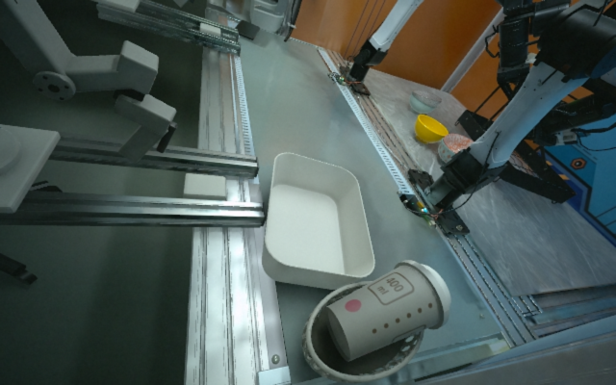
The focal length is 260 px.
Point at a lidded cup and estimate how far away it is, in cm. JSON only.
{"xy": [377, 304], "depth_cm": 27.5}
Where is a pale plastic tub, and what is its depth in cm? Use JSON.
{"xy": [306, 206], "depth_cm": 48.2}
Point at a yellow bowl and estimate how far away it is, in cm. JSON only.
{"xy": [426, 132], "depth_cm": 81.4}
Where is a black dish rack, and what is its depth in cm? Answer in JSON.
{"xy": [551, 188], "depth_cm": 84.3}
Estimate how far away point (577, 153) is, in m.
1.005
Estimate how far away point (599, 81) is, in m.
0.511
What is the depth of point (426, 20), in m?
1.216
